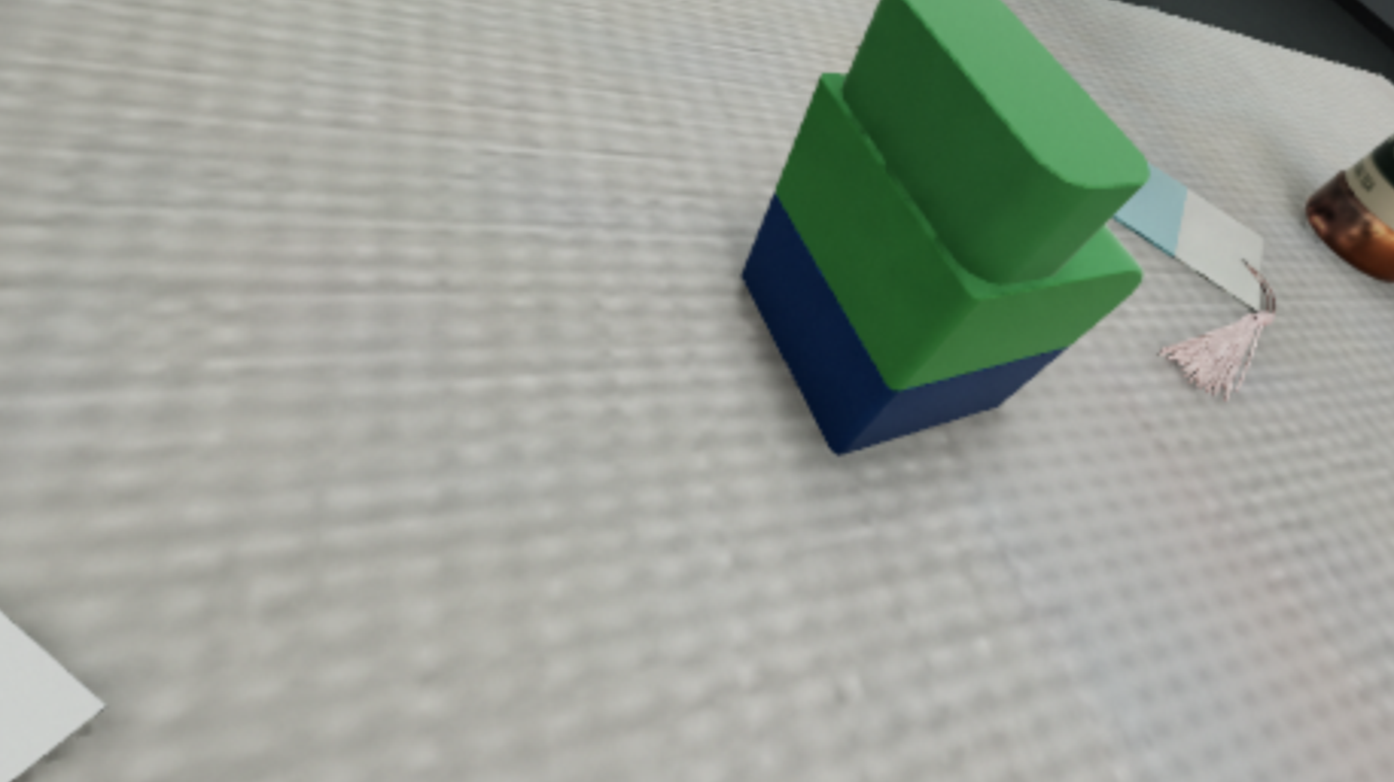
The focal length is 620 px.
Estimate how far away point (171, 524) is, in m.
0.109
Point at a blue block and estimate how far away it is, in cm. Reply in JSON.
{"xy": [838, 412], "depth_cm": 15.5}
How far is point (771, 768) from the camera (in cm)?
11.9
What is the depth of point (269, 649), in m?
0.105
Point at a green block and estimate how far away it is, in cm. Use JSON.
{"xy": [972, 135], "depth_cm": 10.5}
